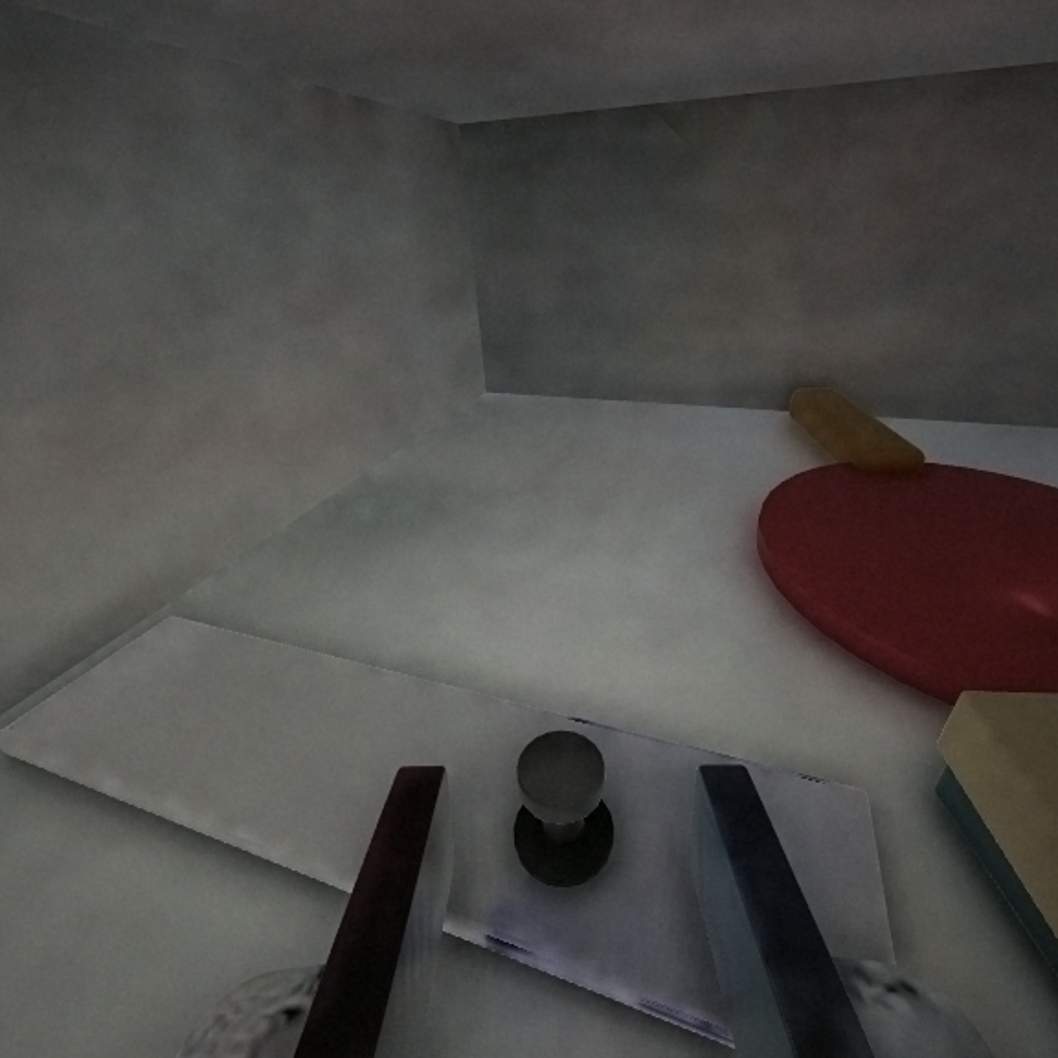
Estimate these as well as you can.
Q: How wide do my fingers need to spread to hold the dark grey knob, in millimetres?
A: Roughly 18 mm.
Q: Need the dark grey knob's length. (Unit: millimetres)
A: It comes to about 27 mm.
